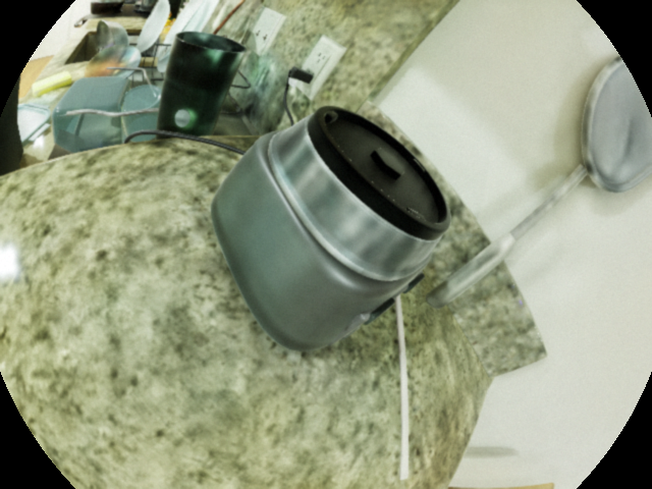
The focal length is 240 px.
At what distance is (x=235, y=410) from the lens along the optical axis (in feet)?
0.394

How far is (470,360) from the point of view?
27.4 centimetres

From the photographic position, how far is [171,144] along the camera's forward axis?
0.675ft

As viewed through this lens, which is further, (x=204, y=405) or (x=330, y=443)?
(x=330, y=443)

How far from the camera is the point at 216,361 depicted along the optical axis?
0.435 feet

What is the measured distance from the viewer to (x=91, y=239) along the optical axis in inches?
4.62

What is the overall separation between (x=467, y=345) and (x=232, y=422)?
0.317 metres

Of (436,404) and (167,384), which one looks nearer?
(167,384)

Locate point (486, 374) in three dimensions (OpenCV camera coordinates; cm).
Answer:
(24.9, 20.2, 27.8)

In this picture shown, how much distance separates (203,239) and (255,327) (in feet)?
0.262

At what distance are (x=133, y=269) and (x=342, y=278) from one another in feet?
0.469

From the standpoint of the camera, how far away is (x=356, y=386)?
0.173m

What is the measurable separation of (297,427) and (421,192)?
192 millimetres

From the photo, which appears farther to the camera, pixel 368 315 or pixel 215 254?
pixel 215 254

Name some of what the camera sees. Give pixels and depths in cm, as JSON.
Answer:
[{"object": "thin white stick", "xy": [404, 422], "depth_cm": 16.8}, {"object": "grey long handled utensil", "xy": [448, 289], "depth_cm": 25.8}]

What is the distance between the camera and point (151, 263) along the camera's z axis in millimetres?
141

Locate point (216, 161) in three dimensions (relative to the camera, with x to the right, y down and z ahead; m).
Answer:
(-0.116, -0.088, 0.228)

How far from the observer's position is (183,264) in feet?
0.510
